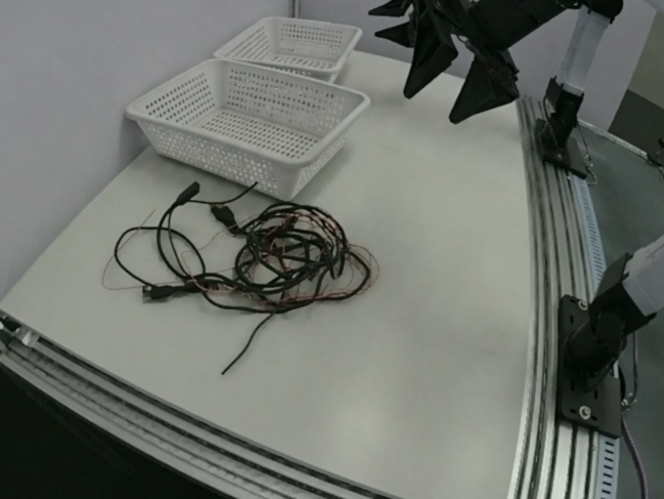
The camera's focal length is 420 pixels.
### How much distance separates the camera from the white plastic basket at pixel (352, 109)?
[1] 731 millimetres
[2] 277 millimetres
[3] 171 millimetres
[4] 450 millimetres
1

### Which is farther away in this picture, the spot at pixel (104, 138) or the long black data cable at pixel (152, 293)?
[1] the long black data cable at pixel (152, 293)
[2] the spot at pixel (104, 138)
2

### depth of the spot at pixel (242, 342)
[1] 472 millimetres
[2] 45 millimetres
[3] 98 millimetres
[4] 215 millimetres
1

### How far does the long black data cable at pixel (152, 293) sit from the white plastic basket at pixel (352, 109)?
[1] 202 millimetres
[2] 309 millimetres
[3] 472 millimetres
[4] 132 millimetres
3

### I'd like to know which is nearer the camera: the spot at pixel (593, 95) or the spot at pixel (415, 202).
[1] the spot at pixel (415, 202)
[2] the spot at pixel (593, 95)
1

